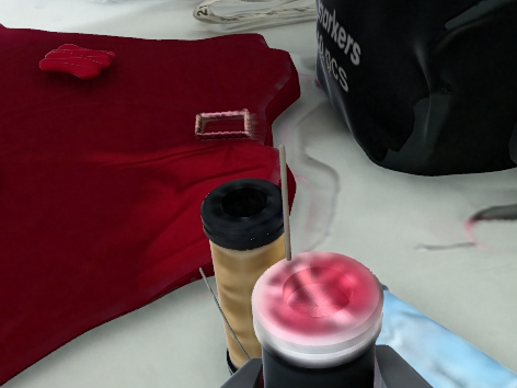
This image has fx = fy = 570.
Out of the cream measuring tape and the black pouch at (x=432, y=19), the TCP is closer to the black pouch.
